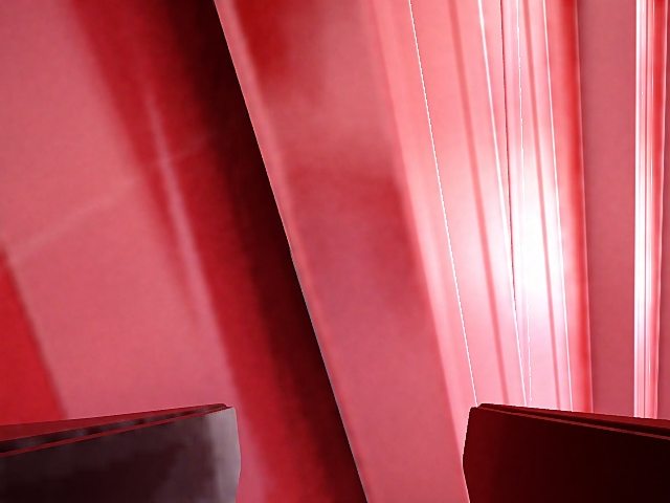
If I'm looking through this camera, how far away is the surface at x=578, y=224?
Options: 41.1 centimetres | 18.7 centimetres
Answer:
41.1 centimetres
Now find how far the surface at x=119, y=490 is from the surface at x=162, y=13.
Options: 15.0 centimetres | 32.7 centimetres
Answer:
15.0 centimetres
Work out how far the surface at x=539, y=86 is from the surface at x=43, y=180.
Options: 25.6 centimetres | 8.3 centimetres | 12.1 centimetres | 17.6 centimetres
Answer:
25.6 centimetres
